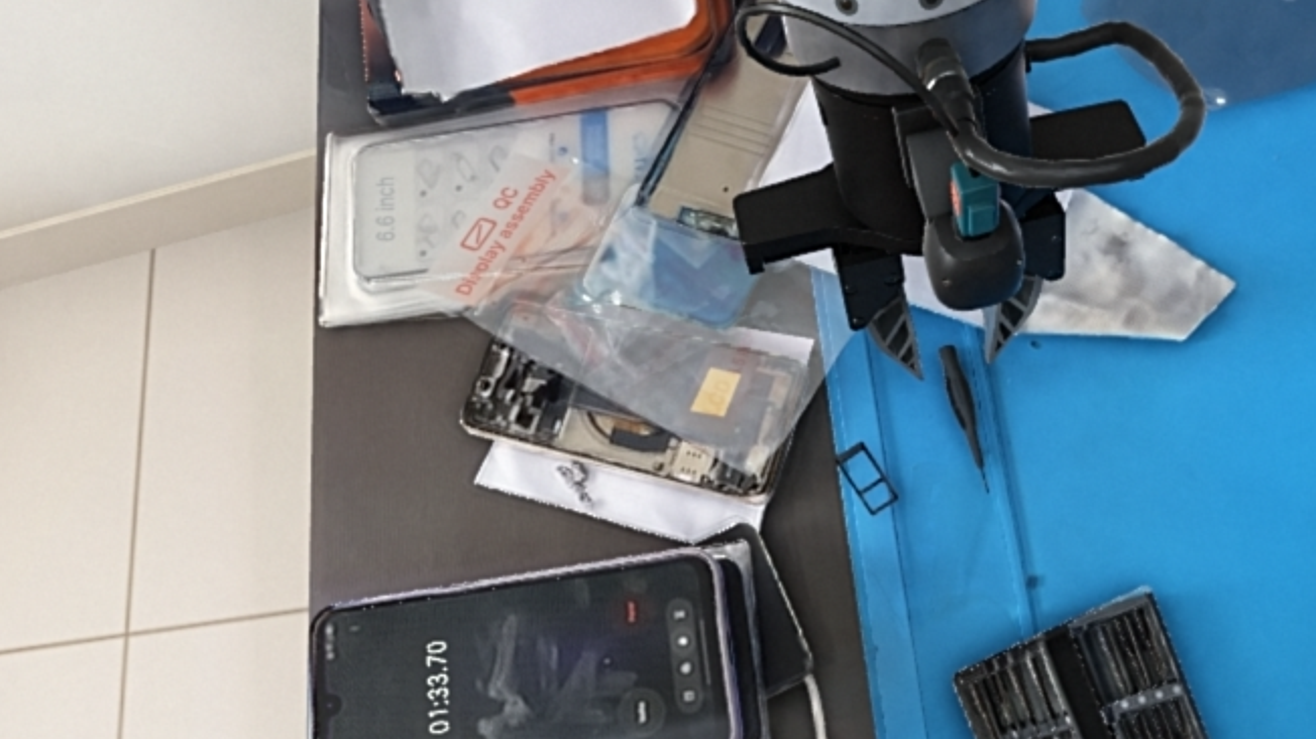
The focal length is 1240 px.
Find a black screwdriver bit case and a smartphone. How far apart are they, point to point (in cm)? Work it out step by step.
Black screwdriver bit case: pixel (1048, 735), depth ≈ 46.9 cm
Smartphone: pixel (592, 663), depth ≈ 47.2 cm
Gap across the image ≈ 17.5 cm
Depth gap = 47.2 - 46.9 = 0.3 cm
Total distance = √(gap across the image² + depth gap²) = √(17.5² + 0.3²) = 17.5 cm
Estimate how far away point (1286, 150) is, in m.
0.551
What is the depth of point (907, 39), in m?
0.343
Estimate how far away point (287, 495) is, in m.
1.418
